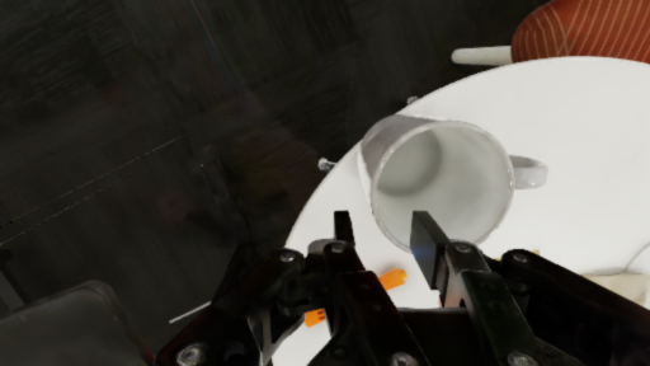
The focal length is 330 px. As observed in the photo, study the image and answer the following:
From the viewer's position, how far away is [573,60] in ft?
1.001

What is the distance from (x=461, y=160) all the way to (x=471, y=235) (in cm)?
7.3

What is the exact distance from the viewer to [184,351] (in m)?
0.076

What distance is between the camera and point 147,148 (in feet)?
3.499

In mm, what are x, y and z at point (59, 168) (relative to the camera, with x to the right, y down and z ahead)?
(-857, -47, 1078)

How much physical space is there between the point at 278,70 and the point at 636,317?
102.2 centimetres

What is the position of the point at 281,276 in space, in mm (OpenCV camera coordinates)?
(-14, 30, 108)

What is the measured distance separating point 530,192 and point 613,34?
42.8 cm

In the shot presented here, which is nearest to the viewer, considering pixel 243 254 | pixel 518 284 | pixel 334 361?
pixel 334 361

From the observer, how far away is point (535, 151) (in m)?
0.328

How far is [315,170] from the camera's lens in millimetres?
1097

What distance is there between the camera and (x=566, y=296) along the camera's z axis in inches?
4.03

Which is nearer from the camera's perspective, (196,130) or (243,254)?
(243,254)

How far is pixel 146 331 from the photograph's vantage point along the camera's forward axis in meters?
1.244

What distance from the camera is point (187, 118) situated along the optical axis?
41.14 inches

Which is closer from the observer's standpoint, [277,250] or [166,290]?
[277,250]

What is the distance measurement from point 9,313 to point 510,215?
1.794 feet
